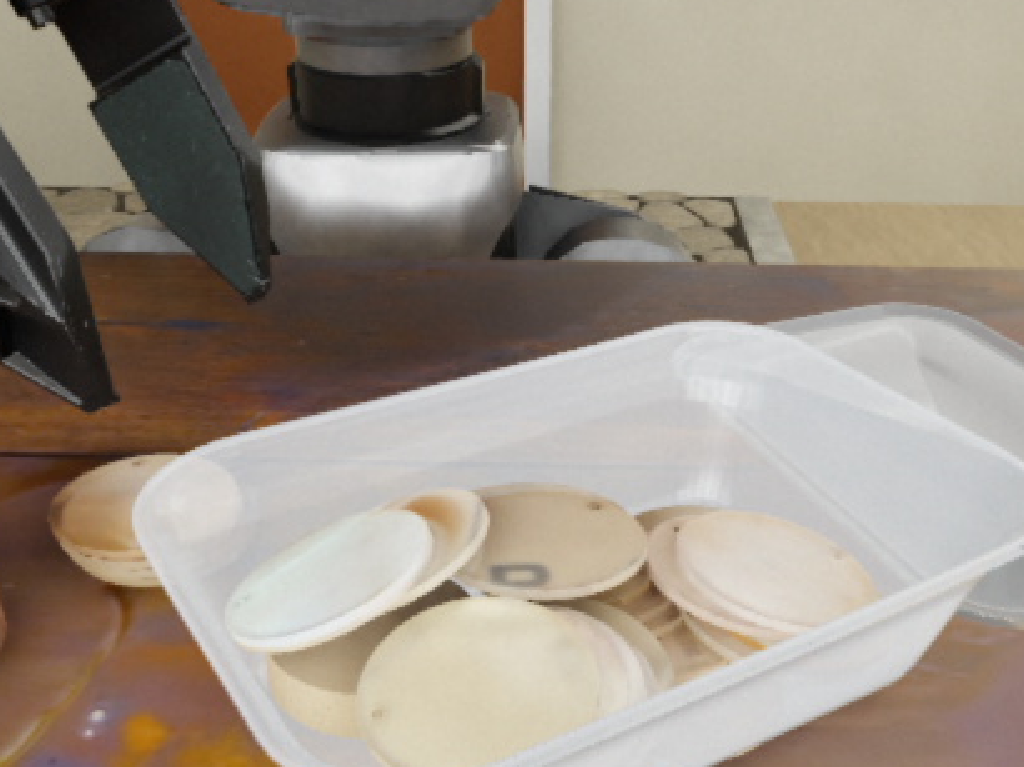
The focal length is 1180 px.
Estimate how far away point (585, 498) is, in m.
0.290
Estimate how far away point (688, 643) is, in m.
0.271
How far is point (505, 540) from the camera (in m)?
0.270
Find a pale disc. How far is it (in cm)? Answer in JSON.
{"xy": [293, 583], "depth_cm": 26.0}
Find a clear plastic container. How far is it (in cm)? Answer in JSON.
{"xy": [683, 415], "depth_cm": 32.8}
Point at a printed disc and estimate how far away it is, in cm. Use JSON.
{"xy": [590, 543], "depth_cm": 26.9}
